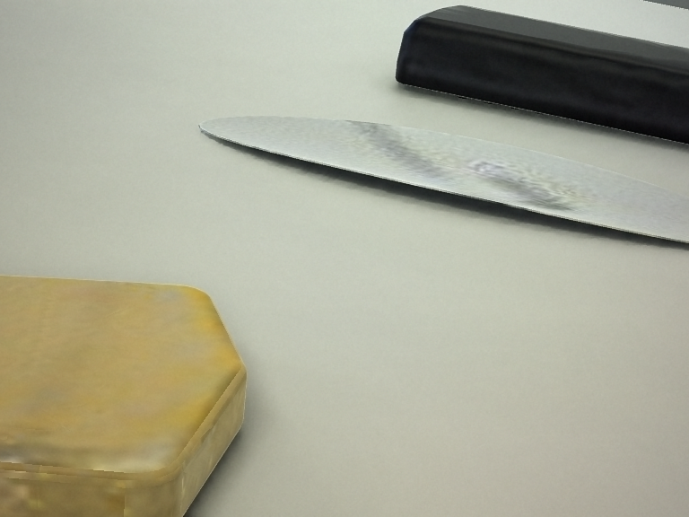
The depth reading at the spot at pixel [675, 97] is 42.3 cm.
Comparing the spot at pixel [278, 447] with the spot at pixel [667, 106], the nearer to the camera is the spot at pixel [278, 447].
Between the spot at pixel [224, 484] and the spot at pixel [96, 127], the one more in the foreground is the spot at pixel [224, 484].
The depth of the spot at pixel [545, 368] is 25.7 cm.
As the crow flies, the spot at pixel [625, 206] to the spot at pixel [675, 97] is 8.0 cm.
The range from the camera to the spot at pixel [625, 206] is 35.7 cm.
